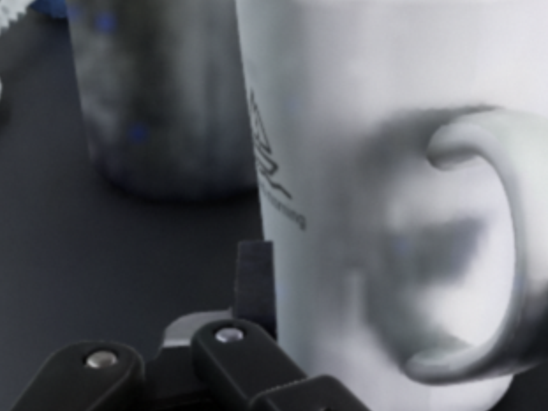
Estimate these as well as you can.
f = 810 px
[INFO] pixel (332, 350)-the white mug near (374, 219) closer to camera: the white mug near (374, 219)
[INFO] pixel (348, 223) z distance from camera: 18.6 centimeters
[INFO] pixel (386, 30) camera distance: 15.7 centimeters
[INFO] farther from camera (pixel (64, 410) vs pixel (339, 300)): pixel (339, 300)
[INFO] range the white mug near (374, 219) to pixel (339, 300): 2.8 centimeters
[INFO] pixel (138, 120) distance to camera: 31.6 centimeters
